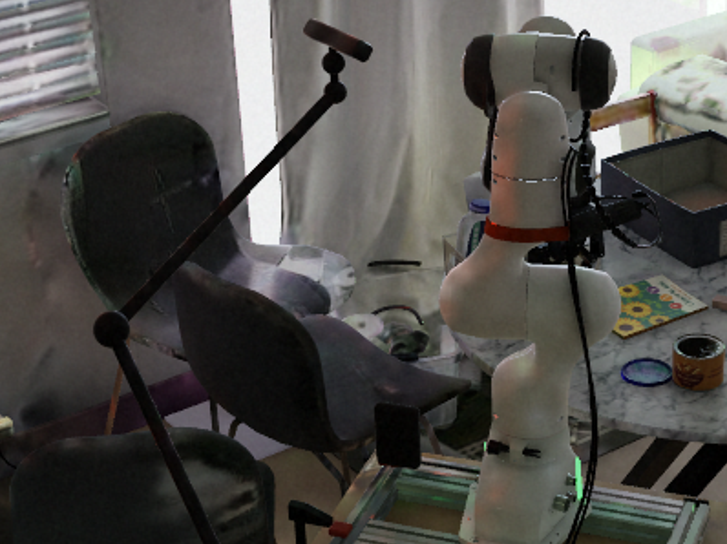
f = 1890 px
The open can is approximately eight centimetres in width.
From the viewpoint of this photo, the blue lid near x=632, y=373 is three hundred nineteen centimetres away.
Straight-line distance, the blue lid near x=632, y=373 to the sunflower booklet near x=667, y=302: twenty-five centimetres.
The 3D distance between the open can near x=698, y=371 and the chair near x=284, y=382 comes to seventy-nine centimetres.
